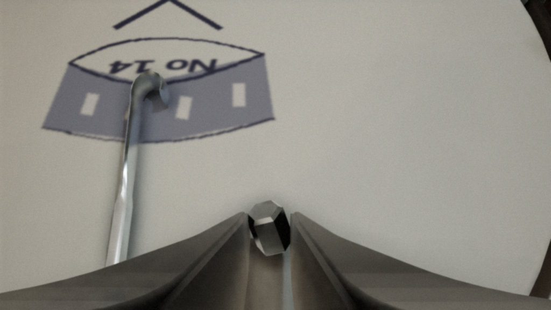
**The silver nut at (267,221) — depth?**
0.095 meters

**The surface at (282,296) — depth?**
0.108 meters

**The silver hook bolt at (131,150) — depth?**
0.122 meters

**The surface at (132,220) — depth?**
0.118 meters

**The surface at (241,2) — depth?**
0.173 meters

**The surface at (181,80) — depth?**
0.148 meters

